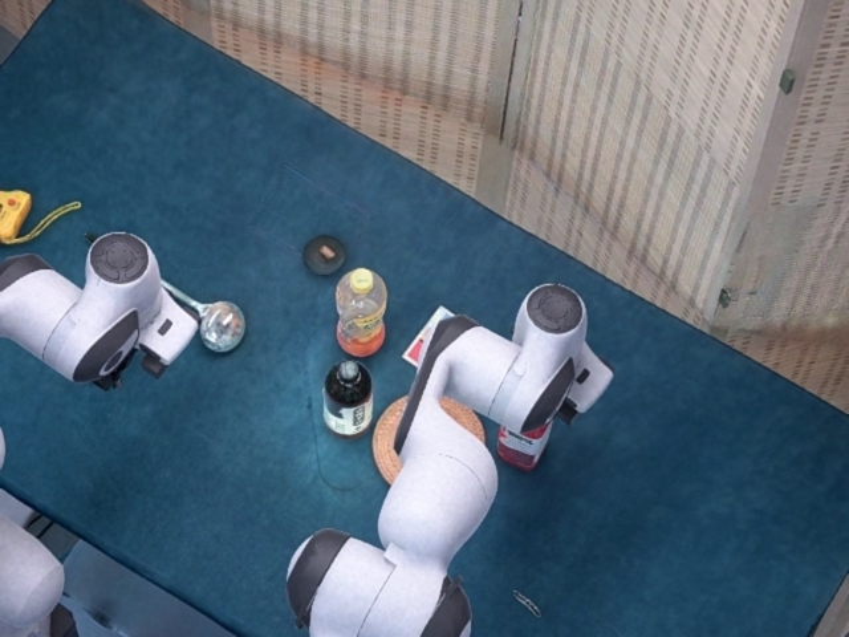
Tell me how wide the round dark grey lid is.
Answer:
0.06 m
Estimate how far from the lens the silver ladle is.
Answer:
4.17 m
